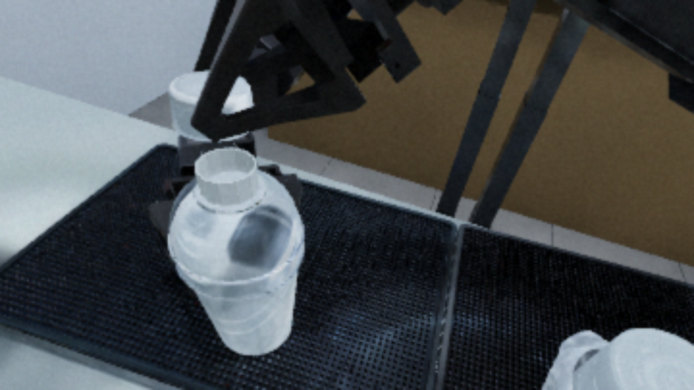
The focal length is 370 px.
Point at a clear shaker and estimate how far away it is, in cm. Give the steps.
Position in the image: (251, 298)
Opposite edges: (188, 285), (298, 212)
Apparent size = √((298 - 188)² + (285 - 212)²) = 132 px
Actual size ≈ 8.7 cm
Distance from the camera = focal length · actual size / apparent size = 370 · 8.7 / 132 = 24.4 cm
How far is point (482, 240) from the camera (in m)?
0.498
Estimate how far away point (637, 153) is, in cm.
154.4
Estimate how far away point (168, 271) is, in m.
0.411
